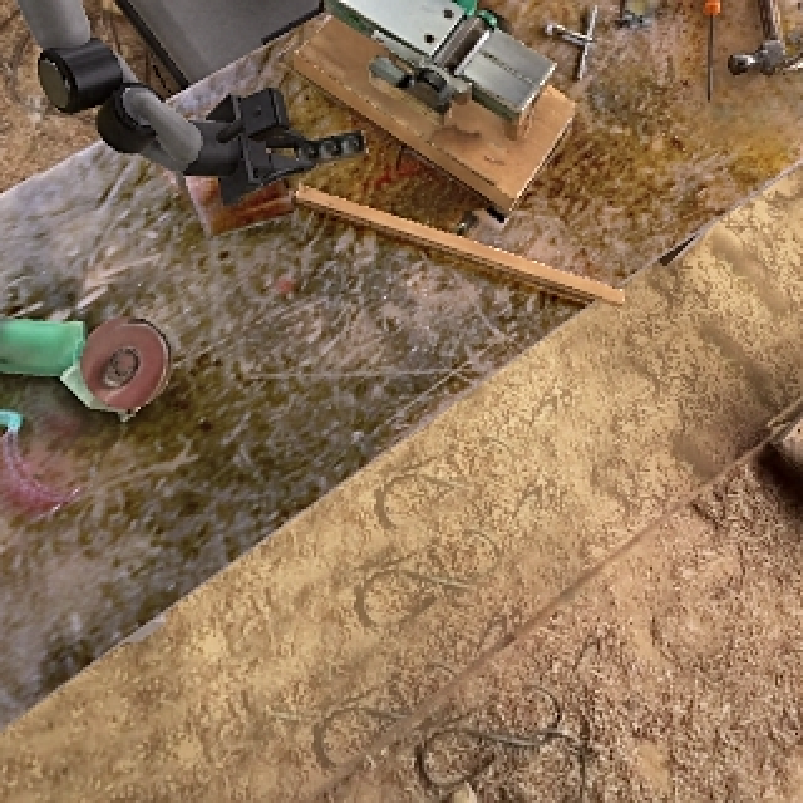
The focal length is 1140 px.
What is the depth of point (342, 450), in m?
1.33
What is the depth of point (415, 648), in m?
2.06
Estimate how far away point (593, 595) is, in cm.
214.5
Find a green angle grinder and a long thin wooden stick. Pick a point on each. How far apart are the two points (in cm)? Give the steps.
Green angle grinder: pixel (144, 360), depth ~ 120.7 cm
Long thin wooden stick: pixel (460, 247), depth ~ 139.3 cm
Offset across the image ~ 35.5 cm
Depth offset = 139.3 - 120.7 = 18.6 cm
Total distance = sqrt(offset across the image**2 + depth offset**2) = sqrt(35.5**2 + 18.6**2) = 40.1 cm
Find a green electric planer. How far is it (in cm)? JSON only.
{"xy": [427, 46], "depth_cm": 128.2}
